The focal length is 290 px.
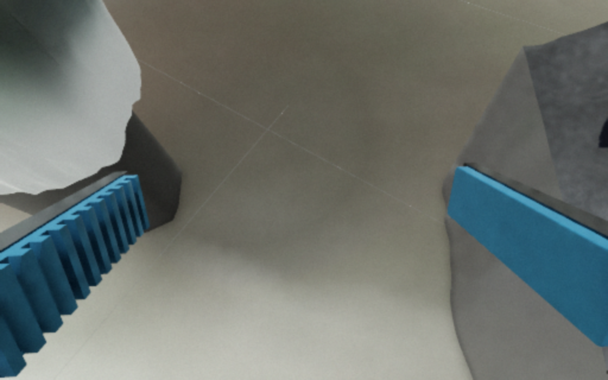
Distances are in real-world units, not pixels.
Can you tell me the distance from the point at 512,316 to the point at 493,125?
0.283 meters

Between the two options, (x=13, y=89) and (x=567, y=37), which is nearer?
(x=13, y=89)

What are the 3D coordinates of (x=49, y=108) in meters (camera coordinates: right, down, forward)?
(-0.270, -0.086, 0.308)

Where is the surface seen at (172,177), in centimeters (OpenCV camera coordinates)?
(-31.0, -2.9, 68.6)

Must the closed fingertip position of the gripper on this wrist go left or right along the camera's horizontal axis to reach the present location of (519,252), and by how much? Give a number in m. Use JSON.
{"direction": "right", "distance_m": 0.047}

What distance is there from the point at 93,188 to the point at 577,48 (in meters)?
0.535

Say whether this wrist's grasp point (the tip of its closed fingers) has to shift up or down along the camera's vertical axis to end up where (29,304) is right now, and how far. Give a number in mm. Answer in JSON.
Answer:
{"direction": "down", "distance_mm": 17}

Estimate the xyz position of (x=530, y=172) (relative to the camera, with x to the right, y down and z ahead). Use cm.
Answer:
(28.6, -2.2, 36.7)

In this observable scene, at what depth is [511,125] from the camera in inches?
16.40

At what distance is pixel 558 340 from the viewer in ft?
0.968

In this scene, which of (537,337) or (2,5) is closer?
(2,5)

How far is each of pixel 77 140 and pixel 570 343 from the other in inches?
22.81

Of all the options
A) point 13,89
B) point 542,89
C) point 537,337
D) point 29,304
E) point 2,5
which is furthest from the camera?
point 542,89

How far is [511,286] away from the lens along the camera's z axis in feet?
1.244

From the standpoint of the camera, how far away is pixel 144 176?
1.844ft

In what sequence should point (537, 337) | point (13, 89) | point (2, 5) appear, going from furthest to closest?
point (537, 337) > point (13, 89) > point (2, 5)

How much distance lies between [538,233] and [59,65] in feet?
1.402

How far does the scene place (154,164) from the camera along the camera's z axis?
1.990 feet

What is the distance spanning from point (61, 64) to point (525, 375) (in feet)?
2.153

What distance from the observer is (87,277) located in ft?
0.200

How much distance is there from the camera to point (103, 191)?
0.069 m

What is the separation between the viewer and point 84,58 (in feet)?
1.177

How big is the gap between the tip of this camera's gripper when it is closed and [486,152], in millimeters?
513

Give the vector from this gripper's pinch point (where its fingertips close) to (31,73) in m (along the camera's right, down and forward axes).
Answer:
(-0.260, -0.114, 0.192)

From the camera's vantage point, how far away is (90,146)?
0.375 metres

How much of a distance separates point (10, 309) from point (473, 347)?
62.2 cm

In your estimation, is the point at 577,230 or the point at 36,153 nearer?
the point at 577,230
